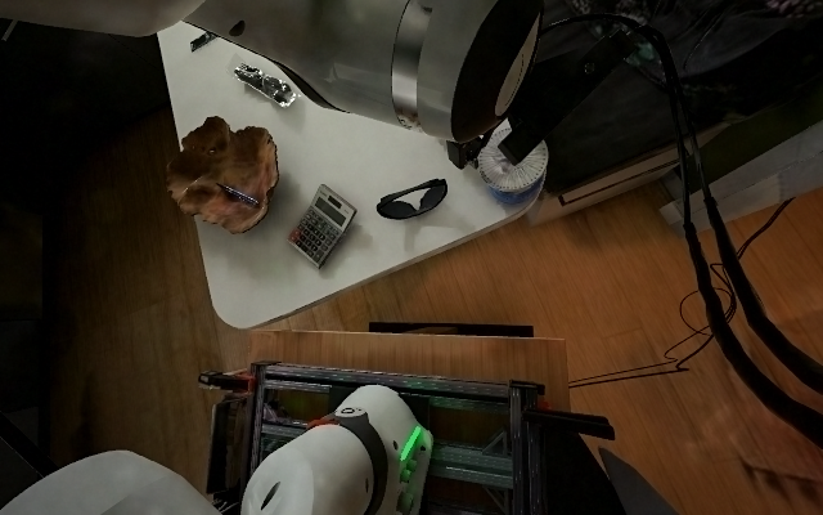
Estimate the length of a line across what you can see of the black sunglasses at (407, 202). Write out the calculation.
Actual size: about 13.4 cm
Edges: (378, 213), (447, 189)
Size in the image = sqrt((447 - 378)^2 + (213 - 189)^2) = 73 px
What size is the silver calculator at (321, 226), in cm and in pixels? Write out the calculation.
Actual size: about 14.3 cm
Edges: (304, 256), (340, 196)
Size in the image = sqrt((340 - 304)^2 + (256 - 196)^2) = 70 px
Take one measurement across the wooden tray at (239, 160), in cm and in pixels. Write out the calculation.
Actual size: about 22.4 cm
Edges: (203, 221), (244, 127)
Size in the image = sqrt((244 - 203)^2 + (221 - 127)^2) = 103 px
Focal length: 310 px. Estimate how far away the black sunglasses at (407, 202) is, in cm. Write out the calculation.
Depth = focal length * actual size / size in the image = 310 * 13.4 / 73 = 56.9 cm
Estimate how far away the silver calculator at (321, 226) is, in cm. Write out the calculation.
Depth = focal length * actual size / size in the image = 310 * 14.3 / 70 = 63.3 cm
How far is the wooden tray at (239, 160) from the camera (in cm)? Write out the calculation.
Depth = focal length * actual size / size in the image = 310 * 22.4 / 103 = 67.4 cm
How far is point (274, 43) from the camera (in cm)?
18.6
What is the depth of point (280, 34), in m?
0.19
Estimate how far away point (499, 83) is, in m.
0.19
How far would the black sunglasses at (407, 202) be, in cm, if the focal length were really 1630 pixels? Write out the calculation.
Depth = focal length * actual size / size in the image = 1630 * 13.4 / 73 = 299.2 cm
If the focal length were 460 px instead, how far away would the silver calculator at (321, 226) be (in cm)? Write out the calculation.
Depth = focal length * actual size / size in the image = 460 * 14.3 / 70 = 94.0 cm
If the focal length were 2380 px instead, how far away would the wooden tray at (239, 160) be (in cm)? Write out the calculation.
Depth = focal length * actual size / size in the image = 2380 * 22.4 / 103 = 517.6 cm
